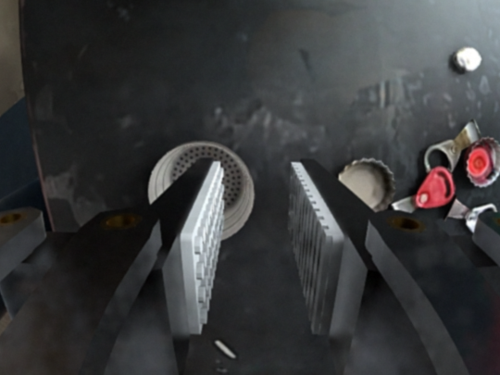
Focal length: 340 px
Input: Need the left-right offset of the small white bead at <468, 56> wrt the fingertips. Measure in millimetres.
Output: 98 millimetres to the right.
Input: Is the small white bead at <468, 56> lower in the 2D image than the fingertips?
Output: No.
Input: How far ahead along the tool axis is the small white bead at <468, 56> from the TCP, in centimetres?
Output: About 4.0 centimetres.
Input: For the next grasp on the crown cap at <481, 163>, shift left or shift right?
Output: Right.
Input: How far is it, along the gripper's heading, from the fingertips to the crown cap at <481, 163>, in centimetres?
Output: About 4.3 centimetres.
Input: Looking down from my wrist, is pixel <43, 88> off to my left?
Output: Yes.
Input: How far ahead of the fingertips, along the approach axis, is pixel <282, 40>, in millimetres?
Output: About 44 millimetres.
